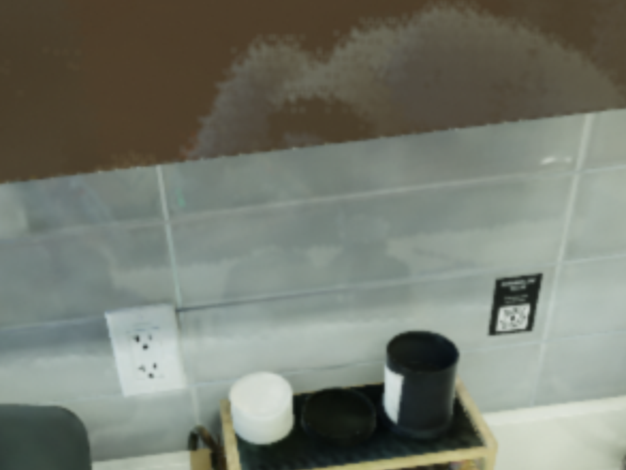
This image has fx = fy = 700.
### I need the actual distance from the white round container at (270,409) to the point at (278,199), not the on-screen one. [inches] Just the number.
8.1

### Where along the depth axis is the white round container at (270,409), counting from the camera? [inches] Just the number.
26.9

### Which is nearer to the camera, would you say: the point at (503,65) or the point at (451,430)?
point at (503,65)

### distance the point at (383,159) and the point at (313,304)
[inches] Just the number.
6.7

